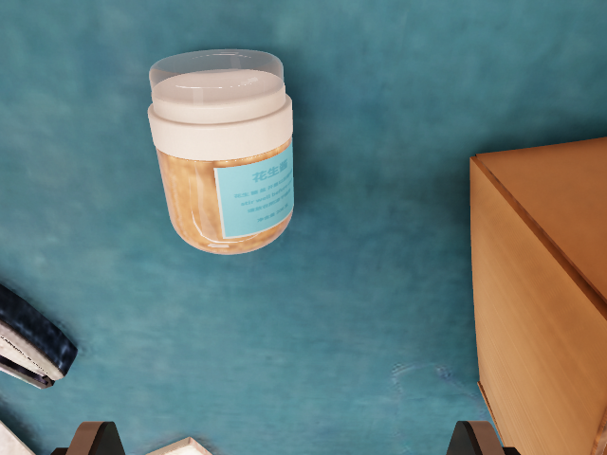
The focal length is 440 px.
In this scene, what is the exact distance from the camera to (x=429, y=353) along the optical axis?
14.81 inches

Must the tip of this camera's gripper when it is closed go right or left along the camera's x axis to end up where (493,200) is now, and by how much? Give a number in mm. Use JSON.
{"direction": "right", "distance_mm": 113}

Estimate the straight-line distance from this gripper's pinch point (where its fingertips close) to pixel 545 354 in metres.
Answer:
0.156

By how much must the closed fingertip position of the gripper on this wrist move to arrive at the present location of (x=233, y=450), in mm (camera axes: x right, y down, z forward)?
(-66, 176, 326)

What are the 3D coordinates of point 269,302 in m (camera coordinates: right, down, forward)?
(-0.026, 0.059, 0.341)

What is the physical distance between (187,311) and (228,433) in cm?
16.2

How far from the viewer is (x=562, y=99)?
26.4 centimetres

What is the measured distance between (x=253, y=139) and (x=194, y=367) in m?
0.250

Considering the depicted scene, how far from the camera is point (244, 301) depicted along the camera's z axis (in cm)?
33.9

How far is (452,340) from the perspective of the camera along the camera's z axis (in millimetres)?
369

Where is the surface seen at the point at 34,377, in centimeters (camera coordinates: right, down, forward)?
(-21.3, 11.9, 34.0)

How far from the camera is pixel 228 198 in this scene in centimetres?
21.0

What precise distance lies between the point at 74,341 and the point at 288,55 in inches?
11.24

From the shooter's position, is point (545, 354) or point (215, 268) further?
point (215, 268)

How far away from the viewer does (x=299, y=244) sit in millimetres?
312

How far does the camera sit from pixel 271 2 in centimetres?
23.0

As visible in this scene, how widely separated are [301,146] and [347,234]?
7.4cm

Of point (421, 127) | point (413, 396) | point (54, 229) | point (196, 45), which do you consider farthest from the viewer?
point (413, 396)

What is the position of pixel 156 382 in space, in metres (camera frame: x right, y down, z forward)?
(-0.131, 0.138, 0.386)

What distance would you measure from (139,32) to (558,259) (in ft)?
0.771

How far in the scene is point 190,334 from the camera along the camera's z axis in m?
0.356

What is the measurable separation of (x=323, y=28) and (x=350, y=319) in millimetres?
217

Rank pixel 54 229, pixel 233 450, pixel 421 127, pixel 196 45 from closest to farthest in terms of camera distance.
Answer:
pixel 196 45, pixel 421 127, pixel 54 229, pixel 233 450

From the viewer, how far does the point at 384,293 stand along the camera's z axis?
1.114 feet

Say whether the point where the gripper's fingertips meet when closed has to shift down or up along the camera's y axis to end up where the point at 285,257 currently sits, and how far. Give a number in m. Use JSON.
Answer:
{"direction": "up", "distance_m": 0.030}

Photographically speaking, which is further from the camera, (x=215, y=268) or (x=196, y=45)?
(x=215, y=268)

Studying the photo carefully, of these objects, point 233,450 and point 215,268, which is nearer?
point 215,268
